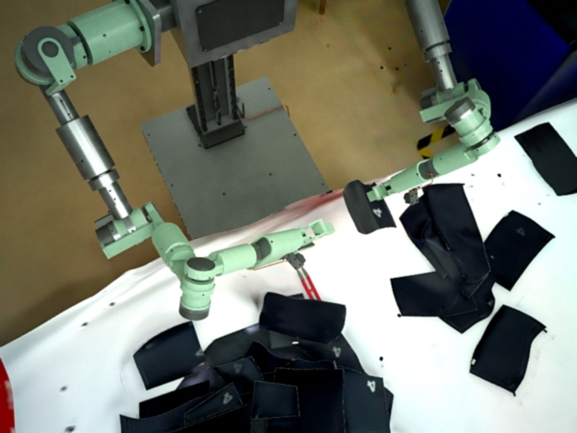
Find the distance between the spot at <203, 126> and the black cloth at <296, 315>. Tell me briefly.
About 0.86 m, straight-line.
Work out how far the black cloth at <296, 315> is from the camera's viewpoint. Tell me briefly.
It's roughly 1.45 m from the lens.
distance from camera to the spot at <203, 126>? Tell me briefly.
I'd estimate 2.00 m.
